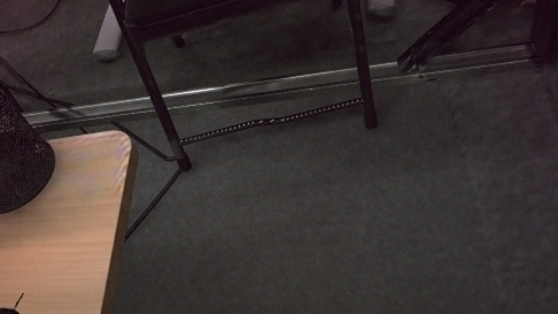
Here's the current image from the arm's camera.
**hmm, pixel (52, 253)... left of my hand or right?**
Easy: left.

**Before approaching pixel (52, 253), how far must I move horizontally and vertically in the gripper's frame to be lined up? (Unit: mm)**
It's 188mm left and 221mm down.

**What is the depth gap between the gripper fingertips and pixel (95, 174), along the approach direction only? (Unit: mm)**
Looks like 371mm.

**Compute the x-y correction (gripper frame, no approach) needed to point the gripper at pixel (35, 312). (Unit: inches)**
Move the gripper 7.4in left and 9.6in down.

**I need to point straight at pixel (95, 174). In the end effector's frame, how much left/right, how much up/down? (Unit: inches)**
Go 6.6in left and 7.3in down.

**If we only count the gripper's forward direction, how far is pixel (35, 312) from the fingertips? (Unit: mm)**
Estimated 261mm.

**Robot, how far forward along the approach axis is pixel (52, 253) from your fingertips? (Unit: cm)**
30.5cm from the fingertips.

